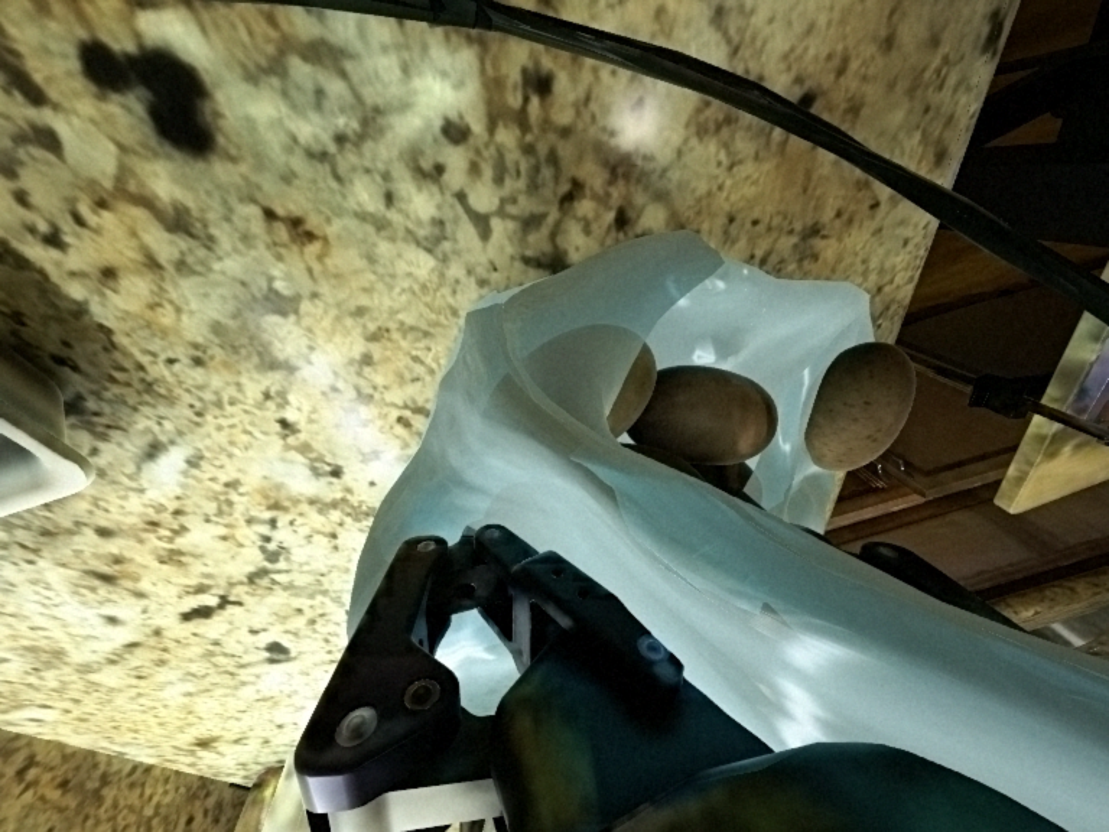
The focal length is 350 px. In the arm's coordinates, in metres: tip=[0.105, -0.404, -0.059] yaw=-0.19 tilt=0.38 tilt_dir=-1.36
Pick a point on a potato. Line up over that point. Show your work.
Potato: pixel (846, 429)
Spot straight below the gripper: (606, 470)
Gap right in the picture ≈ 0.112 m
Gap up in the picture ≈ 0.028 m
Picture right, in the arm's axes = (cos(yaw), sin(yaw)) = (cos(-0.19), sin(-0.19)) = (0.982, -0.189)
Picture up, in the arm's axes = (-sin(yaw), cos(yaw)) = (0.189, 0.982)
Move = gap right × picture right + gap up × picture up = 0.112 × (0.982, -0.189) + 0.028 × (0.189, 0.982) = (0.115, 0.006) m
New position = tip + move = (0.105, -0.404) + (0.115, 0.006) = (0.220, -0.398) m
Length of the move = √(0.115² + 0.006²) = 0.115 m
Lined up before moving (within 0.02 m)? 0.115 ≥ 0.02, so no
